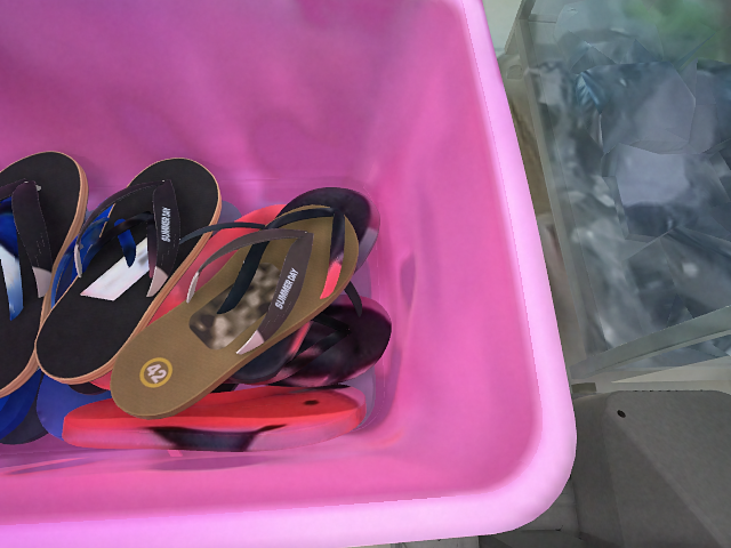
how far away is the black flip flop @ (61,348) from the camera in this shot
0.364 meters or so.
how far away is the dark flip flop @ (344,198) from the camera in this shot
0.484 meters or so.
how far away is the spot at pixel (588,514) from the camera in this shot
0.595 meters or so.
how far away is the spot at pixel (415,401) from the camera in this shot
0.377 meters or so.
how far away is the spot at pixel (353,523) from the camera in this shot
0.184 meters or so.
